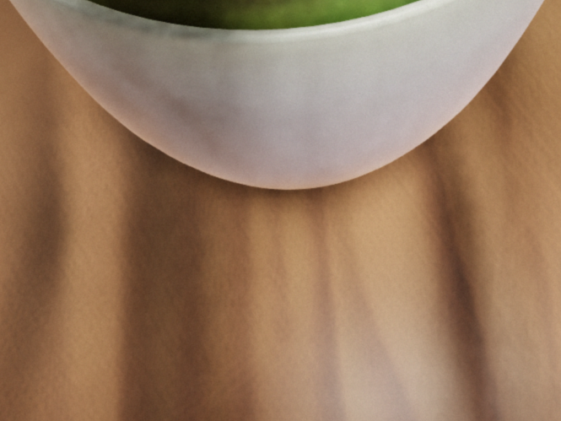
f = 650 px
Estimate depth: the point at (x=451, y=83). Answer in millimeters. about 90 mm
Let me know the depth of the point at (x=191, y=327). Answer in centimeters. about 14.7 cm
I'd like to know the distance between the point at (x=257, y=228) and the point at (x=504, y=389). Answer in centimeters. about 6.5 cm
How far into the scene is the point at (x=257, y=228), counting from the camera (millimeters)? about 154 mm
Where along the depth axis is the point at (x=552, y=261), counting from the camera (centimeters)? about 14.7 cm
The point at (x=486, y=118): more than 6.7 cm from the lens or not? yes
